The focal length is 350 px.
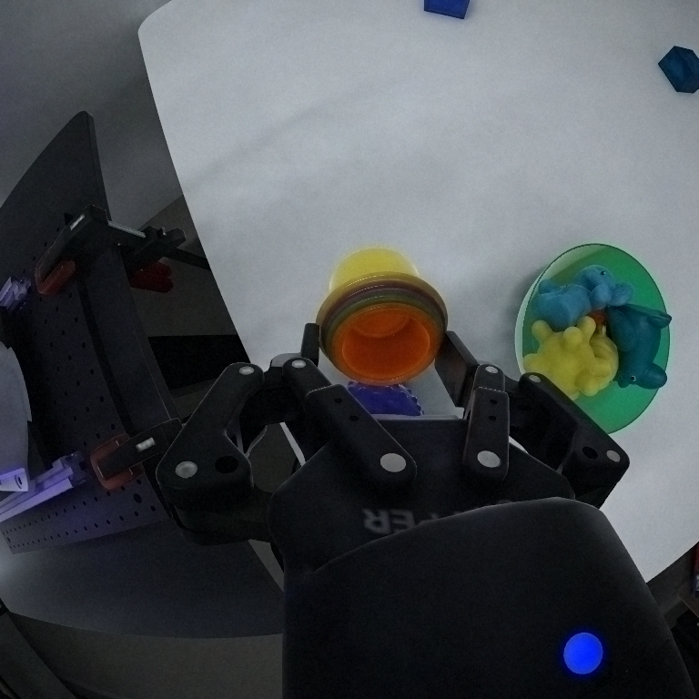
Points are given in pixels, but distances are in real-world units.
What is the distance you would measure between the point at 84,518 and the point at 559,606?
403 mm

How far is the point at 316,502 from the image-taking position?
0.073m

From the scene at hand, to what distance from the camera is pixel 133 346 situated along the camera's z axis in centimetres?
24.6

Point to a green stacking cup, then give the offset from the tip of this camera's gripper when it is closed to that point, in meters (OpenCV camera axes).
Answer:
[363, 304], offset (-0.009, -0.013, -0.032)

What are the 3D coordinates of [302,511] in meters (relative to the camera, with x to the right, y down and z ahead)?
(-0.010, 0.035, 0.070)

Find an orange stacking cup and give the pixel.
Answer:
[397, 357]

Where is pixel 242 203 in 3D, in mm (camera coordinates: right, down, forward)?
(-114, -156, 337)

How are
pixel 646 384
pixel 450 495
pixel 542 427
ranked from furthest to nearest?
pixel 646 384
pixel 542 427
pixel 450 495

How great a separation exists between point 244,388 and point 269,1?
57.5cm

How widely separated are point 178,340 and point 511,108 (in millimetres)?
494

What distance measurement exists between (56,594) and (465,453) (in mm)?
640

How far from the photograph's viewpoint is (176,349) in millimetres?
406

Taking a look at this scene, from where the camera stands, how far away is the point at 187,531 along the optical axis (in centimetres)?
7.7

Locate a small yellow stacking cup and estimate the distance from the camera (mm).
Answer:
(342, 280), 163 mm

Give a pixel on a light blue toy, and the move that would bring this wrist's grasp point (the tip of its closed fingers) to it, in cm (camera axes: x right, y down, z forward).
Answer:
(551, 305), offset (13.5, -2.8, 5.3)

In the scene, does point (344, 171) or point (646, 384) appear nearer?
point (646, 384)

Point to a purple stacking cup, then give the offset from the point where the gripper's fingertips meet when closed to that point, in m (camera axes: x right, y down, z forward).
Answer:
(336, 306), offset (-0.020, -0.013, -0.026)

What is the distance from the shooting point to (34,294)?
252 mm

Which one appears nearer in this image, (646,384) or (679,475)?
(646,384)

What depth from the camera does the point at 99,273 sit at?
0.250 m

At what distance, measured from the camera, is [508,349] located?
30.9 centimetres

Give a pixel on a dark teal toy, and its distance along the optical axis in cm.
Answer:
[637, 323], 20.5 cm

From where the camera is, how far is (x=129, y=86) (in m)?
0.492
